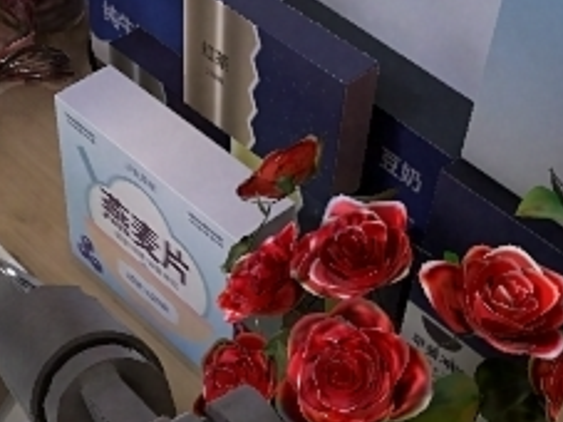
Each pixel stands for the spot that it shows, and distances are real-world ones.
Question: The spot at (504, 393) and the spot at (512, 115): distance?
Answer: 24.4 cm

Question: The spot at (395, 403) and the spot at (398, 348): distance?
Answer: 3.4 cm

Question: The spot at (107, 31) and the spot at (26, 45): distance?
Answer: 11.2 cm

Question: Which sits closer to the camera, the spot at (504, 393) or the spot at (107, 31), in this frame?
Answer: The spot at (504, 393)

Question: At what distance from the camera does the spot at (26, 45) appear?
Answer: 144.1 cm

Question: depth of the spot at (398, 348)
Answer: 68.9 cm

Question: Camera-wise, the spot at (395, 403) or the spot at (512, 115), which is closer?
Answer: The spot at (395, 403)

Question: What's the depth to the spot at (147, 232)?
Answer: 108.0 cm

